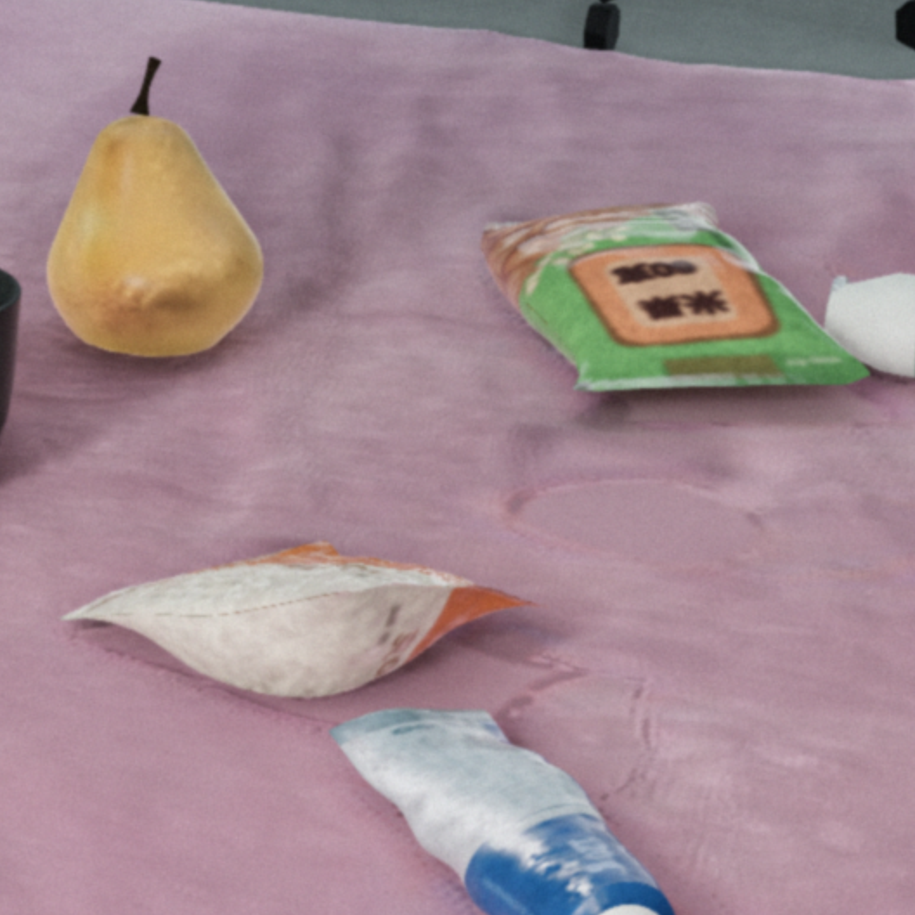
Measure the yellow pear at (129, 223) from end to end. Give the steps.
True span ≈ 7.9 cm
Opposite edges: (90, 151), (198, 351)
Span in the image = √((198 - 90)² + (351 - 151)²) = 227 px
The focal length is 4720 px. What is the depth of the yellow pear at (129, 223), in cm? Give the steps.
Depth = focal length · true span / span in the image = 4720 · 7.9 / 227 = 164.3 cm
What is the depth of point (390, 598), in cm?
137.2
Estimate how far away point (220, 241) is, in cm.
165.2
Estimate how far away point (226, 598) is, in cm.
137.9
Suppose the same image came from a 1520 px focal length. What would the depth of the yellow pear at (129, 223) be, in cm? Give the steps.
Depth = focal length · true span / span in the image = 1520 · 7.9 / 227 = 52.9 cm
